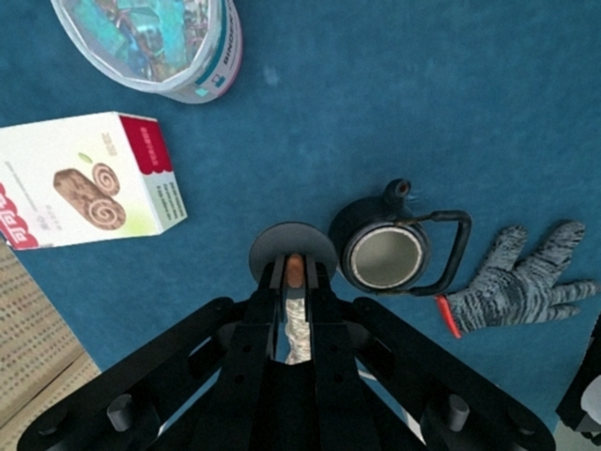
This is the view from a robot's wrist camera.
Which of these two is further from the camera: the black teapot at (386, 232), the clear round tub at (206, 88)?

The black teapot is more distant.

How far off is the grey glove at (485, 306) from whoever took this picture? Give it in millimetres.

Roughly 245mm.

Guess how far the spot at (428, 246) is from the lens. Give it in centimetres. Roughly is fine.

It's roughly 17cm from the lens.

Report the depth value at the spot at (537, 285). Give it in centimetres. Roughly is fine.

Approximately 23cm.

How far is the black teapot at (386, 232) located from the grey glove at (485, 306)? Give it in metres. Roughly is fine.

Just about 0.16m.

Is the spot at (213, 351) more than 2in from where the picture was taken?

yes

